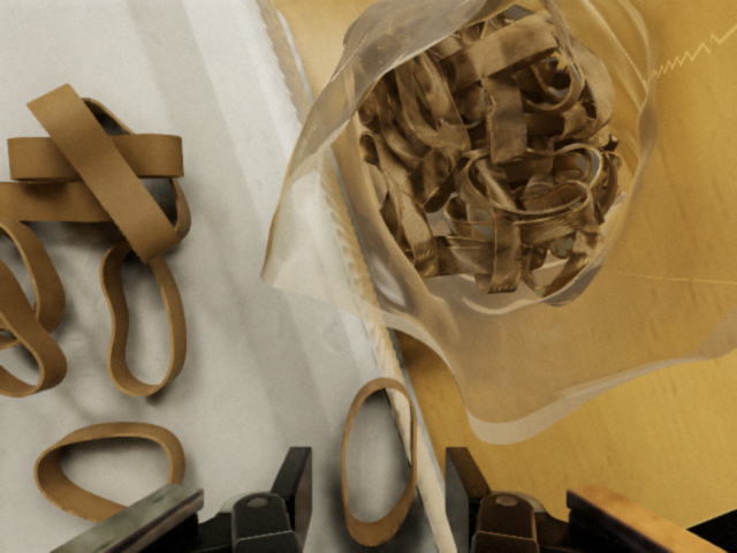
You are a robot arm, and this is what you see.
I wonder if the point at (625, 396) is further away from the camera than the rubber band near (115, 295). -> Yes
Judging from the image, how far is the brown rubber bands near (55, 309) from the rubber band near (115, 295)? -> Approximately 0.7 in
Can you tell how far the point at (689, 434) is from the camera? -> Approximately 13.2 in
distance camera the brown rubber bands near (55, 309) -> Approximately 6.5 in
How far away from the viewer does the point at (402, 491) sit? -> Approximately 6.9 in
